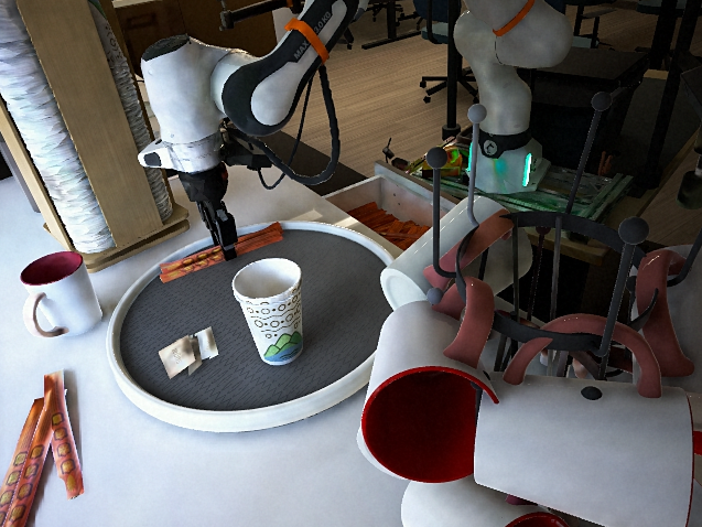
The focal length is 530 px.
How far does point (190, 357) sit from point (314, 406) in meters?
0.197

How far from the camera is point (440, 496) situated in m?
0.393

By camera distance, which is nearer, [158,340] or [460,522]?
[460,522]

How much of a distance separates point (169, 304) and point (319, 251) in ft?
0.857

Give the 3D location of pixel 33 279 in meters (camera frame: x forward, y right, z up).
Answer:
(0.811, -0.487, -0.025)

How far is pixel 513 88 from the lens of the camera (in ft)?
3.719

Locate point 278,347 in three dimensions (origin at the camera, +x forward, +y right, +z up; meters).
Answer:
(0.685, -0.094, -0.109)

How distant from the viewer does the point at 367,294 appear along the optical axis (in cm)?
81.3

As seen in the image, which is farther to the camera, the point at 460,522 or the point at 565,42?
the point at 565,42

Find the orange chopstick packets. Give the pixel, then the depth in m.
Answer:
[184,270], 0.899 m

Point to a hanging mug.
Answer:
[634,434]

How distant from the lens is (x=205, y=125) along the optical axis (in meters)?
0.771

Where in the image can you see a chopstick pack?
(27, 494)

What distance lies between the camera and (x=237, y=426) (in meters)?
0.636

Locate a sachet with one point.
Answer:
(172, 355)

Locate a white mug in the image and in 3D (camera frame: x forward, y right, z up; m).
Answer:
(67, 283), at (0.777, -0.416, -0.030)

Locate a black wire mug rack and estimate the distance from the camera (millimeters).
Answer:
(503, 329), 331 millimeters

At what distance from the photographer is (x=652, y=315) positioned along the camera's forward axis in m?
0.335

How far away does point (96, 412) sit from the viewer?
699mm

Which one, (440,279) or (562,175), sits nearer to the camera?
(440,279)

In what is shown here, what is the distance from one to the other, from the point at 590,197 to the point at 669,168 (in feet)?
1.016

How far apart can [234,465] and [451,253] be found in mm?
388

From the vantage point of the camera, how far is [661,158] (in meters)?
1.397
